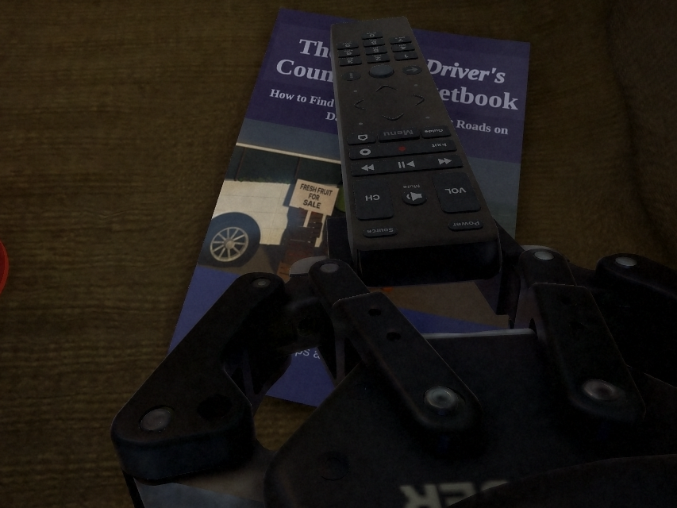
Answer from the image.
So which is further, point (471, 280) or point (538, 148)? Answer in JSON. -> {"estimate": "point (538, 148)"}
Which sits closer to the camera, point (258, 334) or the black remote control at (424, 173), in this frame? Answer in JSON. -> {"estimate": "point (258, 334)"}
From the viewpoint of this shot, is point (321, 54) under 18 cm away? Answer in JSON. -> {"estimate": false}
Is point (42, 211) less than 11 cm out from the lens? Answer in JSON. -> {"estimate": false}
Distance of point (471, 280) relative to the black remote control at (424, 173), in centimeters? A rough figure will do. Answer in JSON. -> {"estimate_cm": 4}
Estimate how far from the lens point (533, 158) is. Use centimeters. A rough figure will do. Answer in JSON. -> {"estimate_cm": 27}
